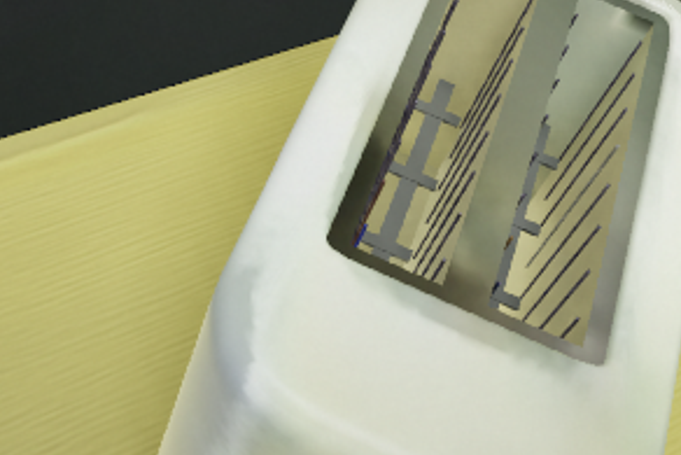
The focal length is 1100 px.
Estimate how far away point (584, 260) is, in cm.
34.9
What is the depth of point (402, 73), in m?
0.356
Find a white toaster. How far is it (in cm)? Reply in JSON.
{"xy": [521, 99], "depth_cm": 36.0}
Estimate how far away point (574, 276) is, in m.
0.351
